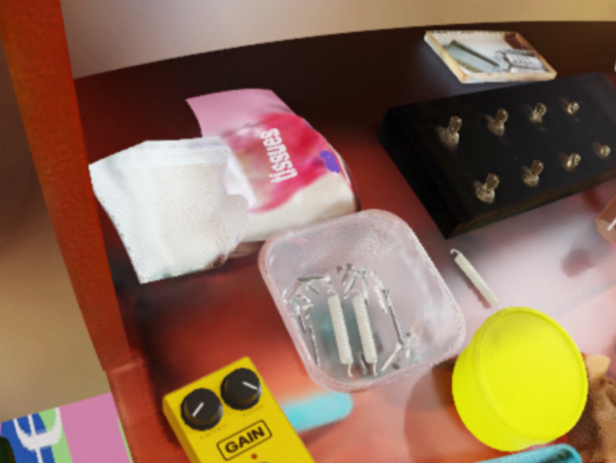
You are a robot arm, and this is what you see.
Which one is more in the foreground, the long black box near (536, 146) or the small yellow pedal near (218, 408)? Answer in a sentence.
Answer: Looking at the long black box near (536, 146) and the small yellow pedal near (218, 408), what sits nearer the lens is the small yellow pedal.
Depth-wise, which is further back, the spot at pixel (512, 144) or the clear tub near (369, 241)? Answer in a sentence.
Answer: Of the spot at pixel (512, 144) and the clear tub near (369, 241), the more remote from the camera is the spot at pixel (512, 144).
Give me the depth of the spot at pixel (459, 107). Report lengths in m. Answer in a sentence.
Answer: The estimated depth of the spot at pixel (459, 107) from the camera is 0.501 metres.
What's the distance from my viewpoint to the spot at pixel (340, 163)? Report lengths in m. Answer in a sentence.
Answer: The spot at pixel (340, 163) appears at a camera distance of 0.414 metres.
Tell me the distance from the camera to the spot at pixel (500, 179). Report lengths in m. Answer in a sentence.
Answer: The z-distance from the camera to the spot at pixel (500, 179) is 0.465 metres.
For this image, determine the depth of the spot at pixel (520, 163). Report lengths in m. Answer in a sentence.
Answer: The camera's distance to the spot at pixel (520, 163) comes out to 0.484 metres.
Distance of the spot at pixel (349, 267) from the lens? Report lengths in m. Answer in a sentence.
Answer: The distance between the lens and the spot at pixel (349, 267) is 0.399 metres.
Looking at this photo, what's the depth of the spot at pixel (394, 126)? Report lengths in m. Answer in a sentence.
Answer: The camera depth at the spot at pixel (394, 126) is 0.472 metres.
